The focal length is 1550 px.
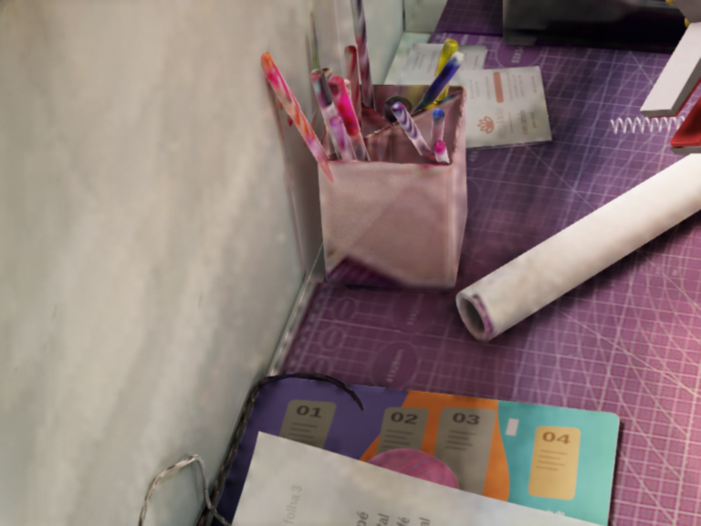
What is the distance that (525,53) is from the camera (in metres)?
1.146

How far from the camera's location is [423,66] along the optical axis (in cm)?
114.0

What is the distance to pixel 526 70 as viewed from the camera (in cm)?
112.5

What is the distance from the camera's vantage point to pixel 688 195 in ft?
3.199

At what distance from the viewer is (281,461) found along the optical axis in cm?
79.2

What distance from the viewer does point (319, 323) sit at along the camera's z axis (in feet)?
3.104

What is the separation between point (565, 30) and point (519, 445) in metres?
0.396

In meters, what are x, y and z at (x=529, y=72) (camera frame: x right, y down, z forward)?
(0.130, -0.138, 1.123)

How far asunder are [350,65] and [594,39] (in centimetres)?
28.2

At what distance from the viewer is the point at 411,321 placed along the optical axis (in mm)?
941

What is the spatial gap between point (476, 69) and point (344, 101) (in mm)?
273

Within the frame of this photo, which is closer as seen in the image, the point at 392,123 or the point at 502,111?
the point at 392,123

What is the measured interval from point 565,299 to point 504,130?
17.4 centimetres

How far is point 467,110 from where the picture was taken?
1094 millimetres

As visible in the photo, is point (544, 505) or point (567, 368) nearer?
point (544, 505)

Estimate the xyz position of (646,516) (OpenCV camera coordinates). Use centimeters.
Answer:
(15.6, 13.4, 81.8)

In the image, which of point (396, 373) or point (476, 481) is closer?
point (476, 481)
